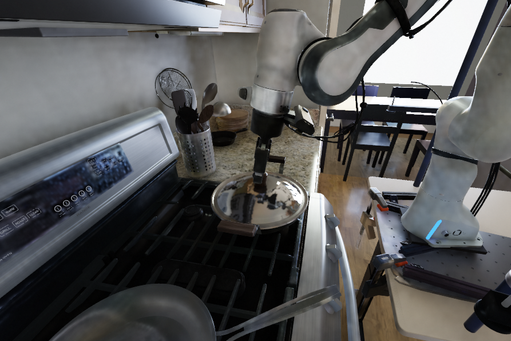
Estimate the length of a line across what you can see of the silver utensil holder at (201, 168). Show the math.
Actual span ≈ 11.5 cm
Edges: (182, 154), (212, 148)
Apparent span = √((212 - 182)² + (154 - 148)²) = 31 px
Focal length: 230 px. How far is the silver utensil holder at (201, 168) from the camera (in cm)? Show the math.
Depth = focal length · actual span / apparent span = 230 · 11.5 / 31 = 85.3 cm
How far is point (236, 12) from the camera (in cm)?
77.7
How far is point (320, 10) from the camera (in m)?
1.121
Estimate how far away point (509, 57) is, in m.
0.452
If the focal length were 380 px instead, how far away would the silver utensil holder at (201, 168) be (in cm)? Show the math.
Depth = focal length · actual span / apparent span = 380 · 11.5 / 31 = 141.0 cm
